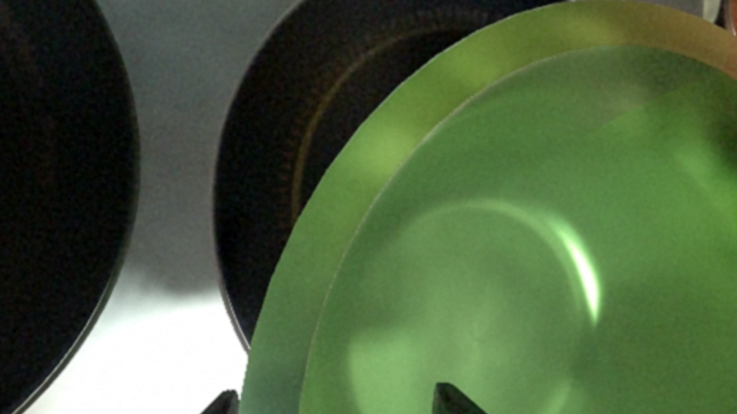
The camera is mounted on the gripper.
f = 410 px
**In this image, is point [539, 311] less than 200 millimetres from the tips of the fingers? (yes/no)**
Yes

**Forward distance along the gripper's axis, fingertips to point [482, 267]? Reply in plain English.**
The axial distance from the jaws to point [482, 267] is 88 millimetres.

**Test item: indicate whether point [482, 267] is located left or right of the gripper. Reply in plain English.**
In the photo, point [482, 267] is found to the right of the gripper.

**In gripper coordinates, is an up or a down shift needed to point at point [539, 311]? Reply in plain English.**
In the gripper frame, the vertical direction toward point [539, 311] is down.

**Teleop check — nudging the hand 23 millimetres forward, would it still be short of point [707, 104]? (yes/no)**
Yes

